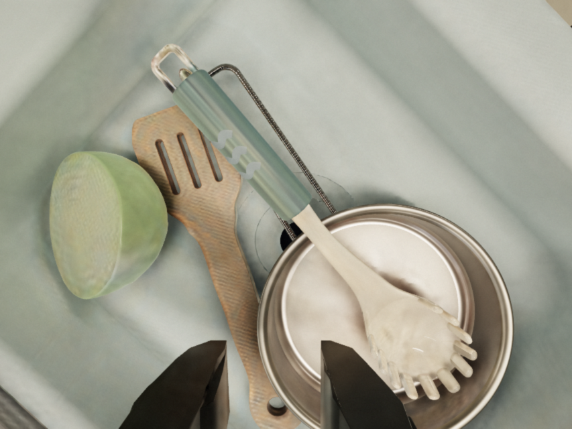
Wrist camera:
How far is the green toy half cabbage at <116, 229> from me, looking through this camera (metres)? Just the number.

0.131

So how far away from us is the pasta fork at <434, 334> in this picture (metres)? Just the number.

0.165

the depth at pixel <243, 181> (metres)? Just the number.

0.172

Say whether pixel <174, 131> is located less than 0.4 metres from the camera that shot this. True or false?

True

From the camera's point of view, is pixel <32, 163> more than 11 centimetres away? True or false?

True

